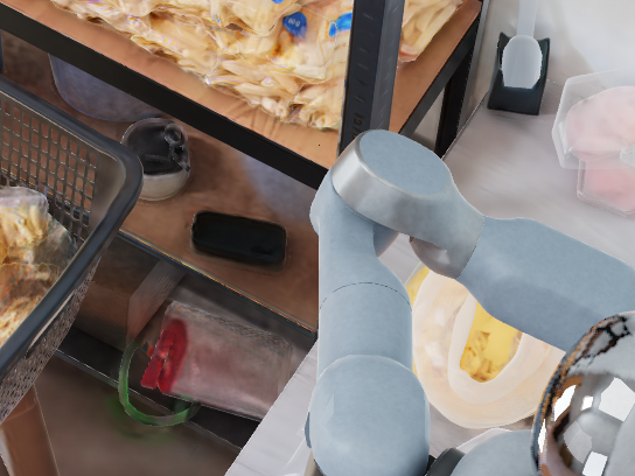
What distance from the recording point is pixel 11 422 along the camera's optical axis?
3.553 m

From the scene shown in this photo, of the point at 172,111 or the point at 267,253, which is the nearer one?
the point at 172,111

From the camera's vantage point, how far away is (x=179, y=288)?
157.01 inches

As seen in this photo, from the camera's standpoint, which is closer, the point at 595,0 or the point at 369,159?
the point at 369,159

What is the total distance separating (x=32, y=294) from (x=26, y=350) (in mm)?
229

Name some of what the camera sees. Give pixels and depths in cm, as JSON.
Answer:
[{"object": "snack bag", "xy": [196, 33], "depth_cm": 320.5}, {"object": "black rounded case", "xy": [246, 231], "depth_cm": 354.7}]

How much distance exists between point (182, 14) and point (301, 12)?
131 millimetres

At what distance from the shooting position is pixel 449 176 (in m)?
2.835

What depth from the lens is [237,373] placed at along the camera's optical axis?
12.583ft

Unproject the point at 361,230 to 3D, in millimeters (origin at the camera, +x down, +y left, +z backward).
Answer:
(-7, -42, -2803)

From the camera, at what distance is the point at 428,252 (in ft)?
9.335

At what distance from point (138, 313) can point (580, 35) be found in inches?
32.94

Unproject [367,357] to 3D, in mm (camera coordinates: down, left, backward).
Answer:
(108, -45, -2625)

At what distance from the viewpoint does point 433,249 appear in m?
2.840

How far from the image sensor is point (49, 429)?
3964 mm

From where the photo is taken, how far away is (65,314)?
3.340 meters

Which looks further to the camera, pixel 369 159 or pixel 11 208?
pixel 11 208

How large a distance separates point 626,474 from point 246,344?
1.613m
